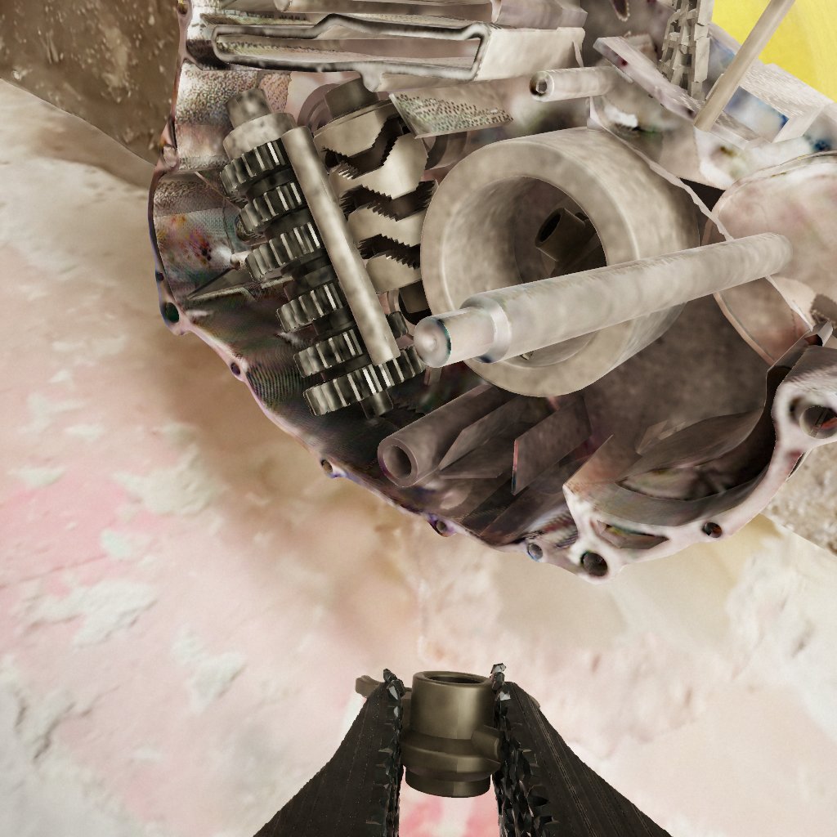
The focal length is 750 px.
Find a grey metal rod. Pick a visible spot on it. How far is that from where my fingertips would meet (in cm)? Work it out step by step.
Where the fingertips would meet: at (446, 701), depth ~ 14.7 cm
Grey metal rod: at (306, 149), depth ~ 26.7 cm
Forward = object depth - fingertip depth = 26.7 - 14.7 = 12.0 cm
Right of the fingertips ~ -4.5 cm
Down from the fingertips ~ -15.1 cm
Straight-line distance = sqrt(forward**2 + right**2 + down**2) = sqrt(12.0**2 + (-4.5)**2 + (-15.1)**2) = 19.8 cm
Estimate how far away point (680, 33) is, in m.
0.207
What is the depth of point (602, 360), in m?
0.224
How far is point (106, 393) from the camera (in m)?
0.503
